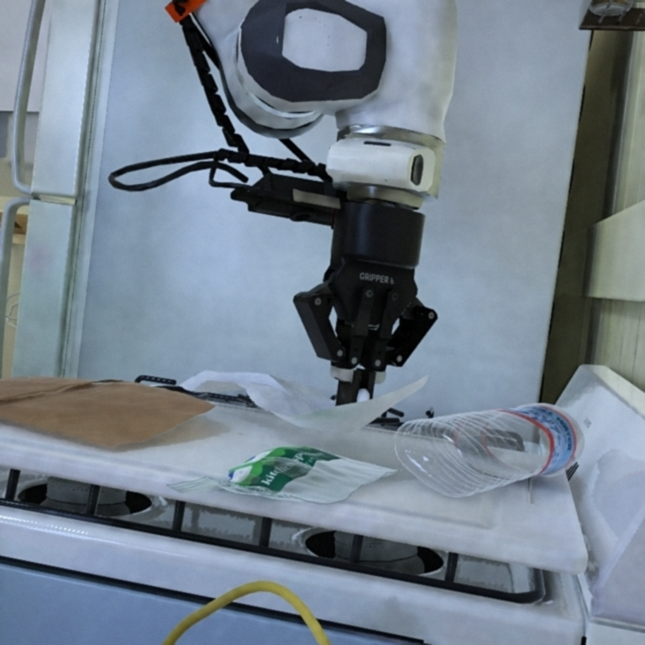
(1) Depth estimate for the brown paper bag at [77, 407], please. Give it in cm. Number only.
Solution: 64.3
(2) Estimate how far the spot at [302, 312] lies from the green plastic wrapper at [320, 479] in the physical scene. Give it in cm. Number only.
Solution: 19.9
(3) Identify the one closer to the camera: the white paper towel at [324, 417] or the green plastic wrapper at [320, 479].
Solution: green plastic wrapper
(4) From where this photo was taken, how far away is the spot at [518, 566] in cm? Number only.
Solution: 62.4
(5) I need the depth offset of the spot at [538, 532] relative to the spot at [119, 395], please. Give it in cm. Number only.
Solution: -18.7
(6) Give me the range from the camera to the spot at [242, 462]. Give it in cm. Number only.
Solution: 58.1
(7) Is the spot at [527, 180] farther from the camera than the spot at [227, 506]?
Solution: Yes
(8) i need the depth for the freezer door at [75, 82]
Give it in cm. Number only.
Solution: 120.8
